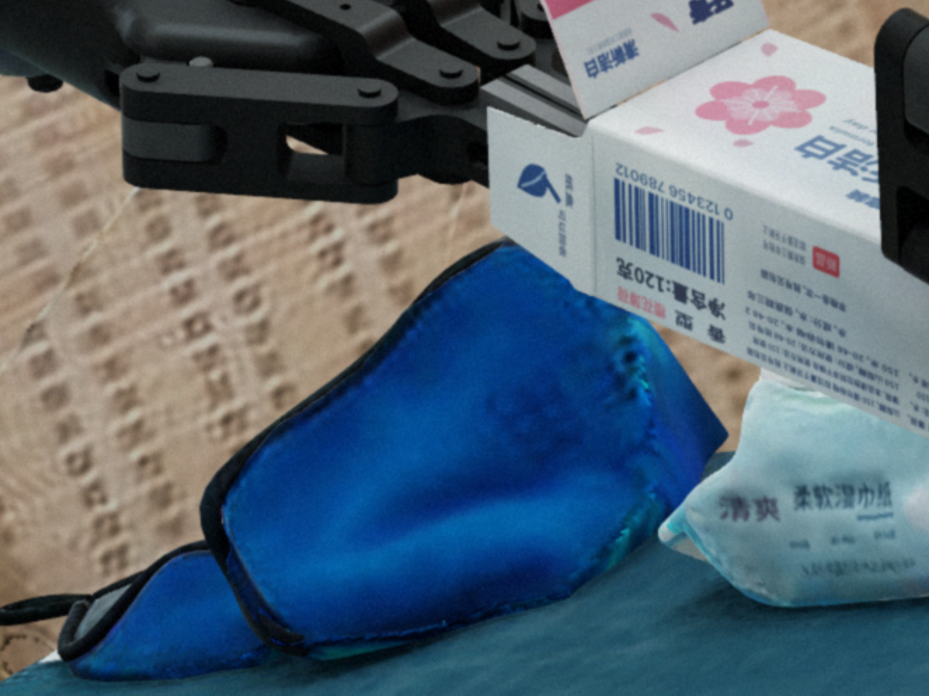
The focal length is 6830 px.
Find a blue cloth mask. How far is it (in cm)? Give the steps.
Position in the image: (555, 444)
Edge pixels: (187, 677), (650, 325)
Span in pixels = √((650 − 187)² + (677 − 325)²) = 582 px
Real span ≈ 17.9 cm
Depth = focal length × real span ÷ span in pixels = 6830 × 17.9 ÷ 582 = 210.1 cm
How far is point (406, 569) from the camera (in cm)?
203.0
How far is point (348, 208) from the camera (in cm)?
239.4
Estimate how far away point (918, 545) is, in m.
1.823
